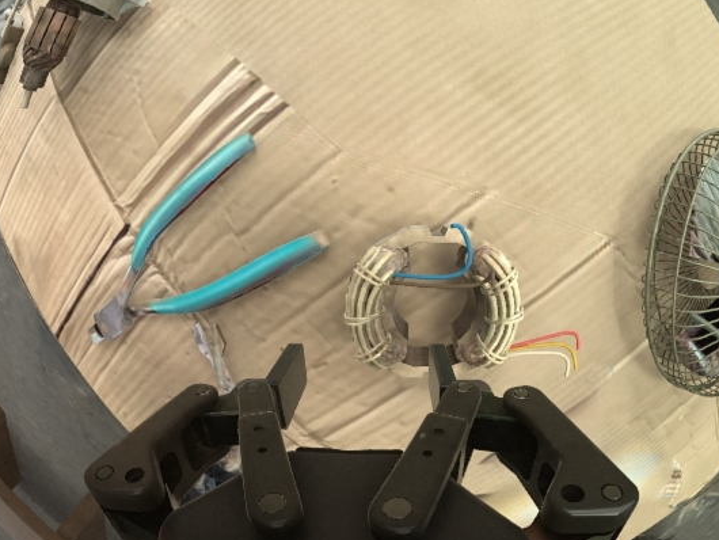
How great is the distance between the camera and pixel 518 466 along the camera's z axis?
0.312 feet

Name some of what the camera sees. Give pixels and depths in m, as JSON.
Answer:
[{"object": "wound stator", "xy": [369, 286], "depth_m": 0.170}, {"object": "silver open end wrench", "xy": [224, 375], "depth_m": 0.257}, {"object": "teal handled pliers", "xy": [115, 312], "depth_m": 0.251}]

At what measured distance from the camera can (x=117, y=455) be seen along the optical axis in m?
0.073

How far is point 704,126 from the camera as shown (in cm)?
17.8

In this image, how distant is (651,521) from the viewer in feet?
0.915

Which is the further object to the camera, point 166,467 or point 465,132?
point 465,132

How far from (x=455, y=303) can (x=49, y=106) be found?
407 mm

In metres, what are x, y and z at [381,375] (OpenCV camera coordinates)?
(0.016, 0.077, 0.251)

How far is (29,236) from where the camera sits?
0.255 metres

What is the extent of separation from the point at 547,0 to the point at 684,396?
1.257 feet

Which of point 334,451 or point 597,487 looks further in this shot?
point 334,451

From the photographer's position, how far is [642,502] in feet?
0.885

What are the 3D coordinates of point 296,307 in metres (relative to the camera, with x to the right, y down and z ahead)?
(-0.044, 0.026, 0.244)

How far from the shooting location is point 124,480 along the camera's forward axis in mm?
65

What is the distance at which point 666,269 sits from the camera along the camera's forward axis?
0.207 meters

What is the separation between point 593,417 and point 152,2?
517 mm

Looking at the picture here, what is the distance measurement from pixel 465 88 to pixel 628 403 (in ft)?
0.984
